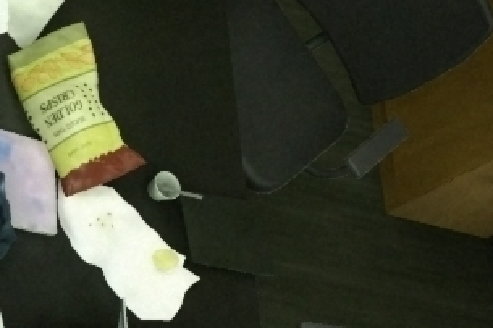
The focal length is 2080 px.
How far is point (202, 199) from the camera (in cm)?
465.9
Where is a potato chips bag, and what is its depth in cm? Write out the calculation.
Location: (73, 125)
Opposite edges: (40, 37), (106, 182)
Span in the image = √((106 − 40)² + (182 − 37)²) = 159 px
Actual span ≈ 34.6 cm
Distance from the camera = focal length × actual span / span in the image = 2080 × 34.6 / 159 = 452.6 cm
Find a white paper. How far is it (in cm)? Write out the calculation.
Location: (152, 291)
Opposite edges: (58, 188), (180, 305)
Span in the image = √((180 − 58)² + (305 − 188)²) = 169 px
Actual span ≈ 37.5 cm
Distance from the camera = focal length × actual span / span in the image = 2080 × 37.5 / 169 = 461.5 cm
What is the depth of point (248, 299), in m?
4.644
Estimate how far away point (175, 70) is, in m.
4.787
